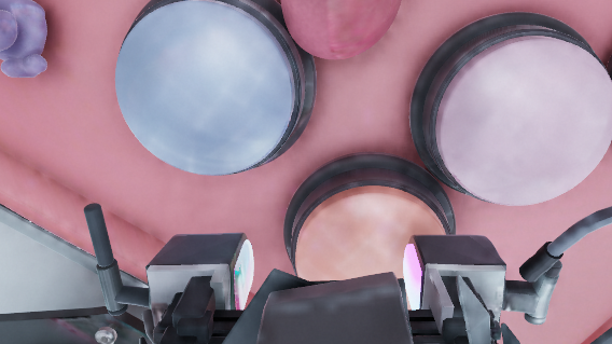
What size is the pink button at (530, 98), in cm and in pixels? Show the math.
Actual span ≈ 8.3 cm
Opposite edges: (426, 168), (595, 55)
Apparent span = √((595 − 426)² + (168 − 55)²) = 203 px
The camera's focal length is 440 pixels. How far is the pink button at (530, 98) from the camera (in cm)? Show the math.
Distance = focal length × actual span / apparent span = 440 × 8.3 / 203 = 18.0 cm
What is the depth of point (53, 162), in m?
0.228
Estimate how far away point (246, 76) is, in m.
0.171
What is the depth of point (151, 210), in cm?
23.7
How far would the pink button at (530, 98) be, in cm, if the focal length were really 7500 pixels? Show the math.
Distance = focal length × actual span / apparent span = 7500 × 8.3 / 203 = 306.7 cm
